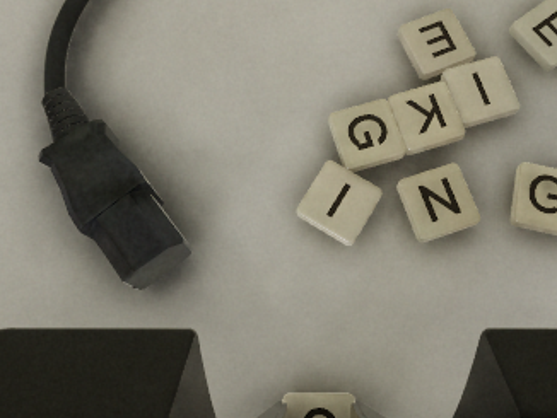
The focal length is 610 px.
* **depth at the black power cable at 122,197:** 16 cm
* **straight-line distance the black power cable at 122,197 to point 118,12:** 7 cm
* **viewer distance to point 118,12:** 20 cm
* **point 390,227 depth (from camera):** 18 cm
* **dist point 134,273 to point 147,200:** 2 cm
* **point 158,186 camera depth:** 18 cm
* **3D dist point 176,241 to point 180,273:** 2 cm
